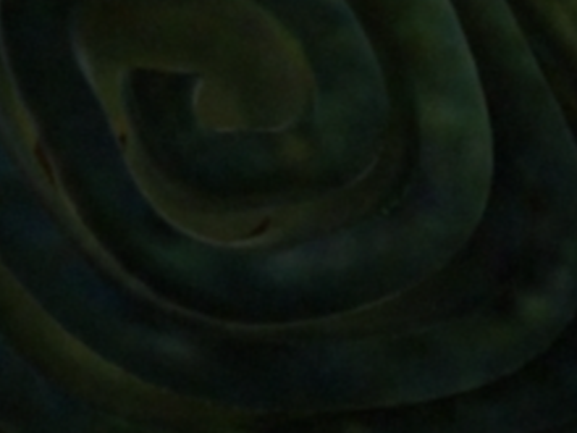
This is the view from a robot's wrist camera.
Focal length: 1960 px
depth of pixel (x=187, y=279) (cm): 14.7
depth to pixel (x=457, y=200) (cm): 14.6
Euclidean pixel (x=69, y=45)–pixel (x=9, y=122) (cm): 2.1
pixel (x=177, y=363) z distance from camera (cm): 14.6
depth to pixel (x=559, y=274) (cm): 15.3
